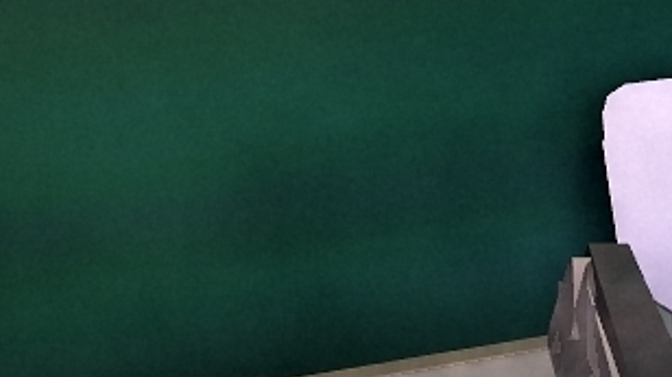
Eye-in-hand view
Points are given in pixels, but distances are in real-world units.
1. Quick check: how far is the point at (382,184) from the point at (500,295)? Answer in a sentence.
My estimate is 3.8 cm.
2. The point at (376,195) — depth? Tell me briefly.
Around 27.2 cm.
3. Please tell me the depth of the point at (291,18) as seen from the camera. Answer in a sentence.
That's 26.7 cm.
